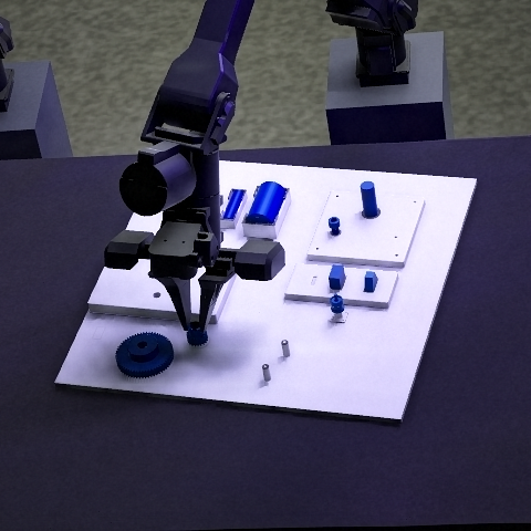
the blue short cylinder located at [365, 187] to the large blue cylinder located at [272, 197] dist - 0.11 m
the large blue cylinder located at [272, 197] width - 0.03 m
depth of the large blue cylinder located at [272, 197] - 2.64 m
